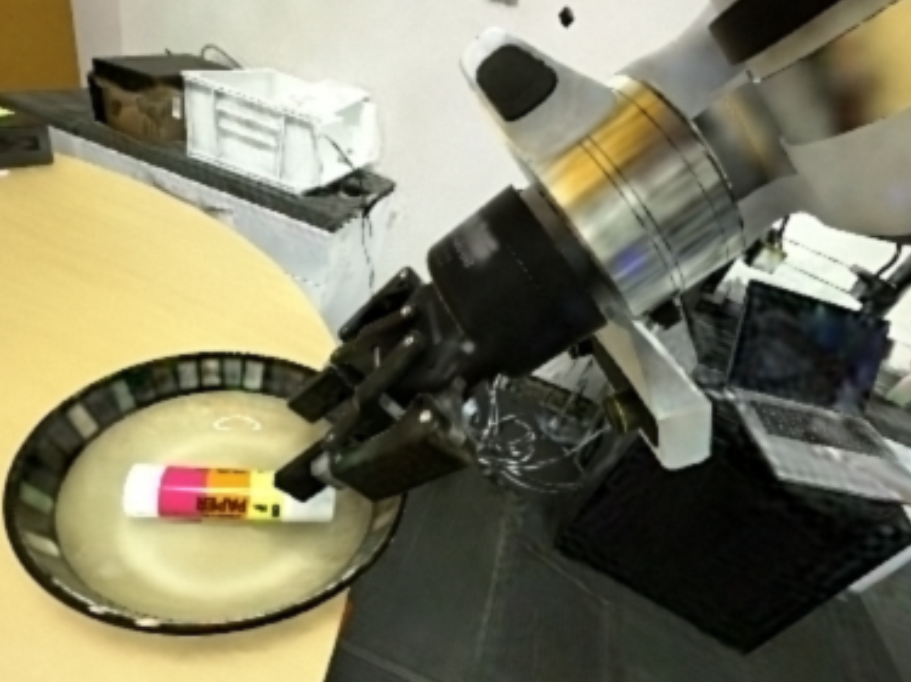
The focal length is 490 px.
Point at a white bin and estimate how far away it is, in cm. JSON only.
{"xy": [275, 129], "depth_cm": 115.3}
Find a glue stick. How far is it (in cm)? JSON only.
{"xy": [180, 496], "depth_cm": 27.2}
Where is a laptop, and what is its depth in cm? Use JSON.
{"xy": [817, 357], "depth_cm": 107.0}
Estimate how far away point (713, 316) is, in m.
1.304
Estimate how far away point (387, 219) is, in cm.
160.7
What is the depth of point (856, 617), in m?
1.424
